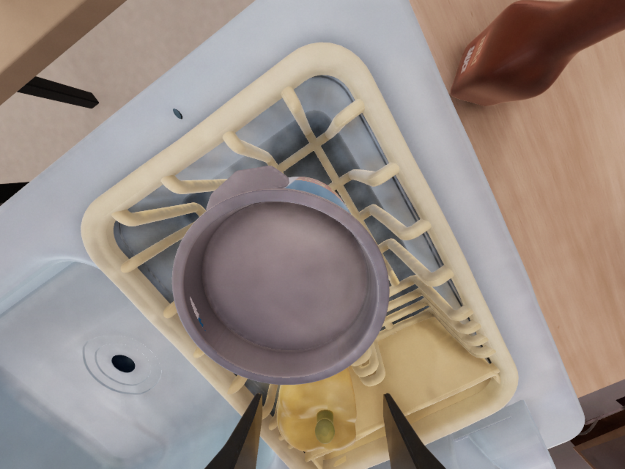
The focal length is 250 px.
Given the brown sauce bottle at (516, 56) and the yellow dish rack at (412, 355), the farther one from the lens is the yellow dish rack.
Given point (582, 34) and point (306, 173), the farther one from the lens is point (306, 173).
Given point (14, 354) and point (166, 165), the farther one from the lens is point (14, 354).
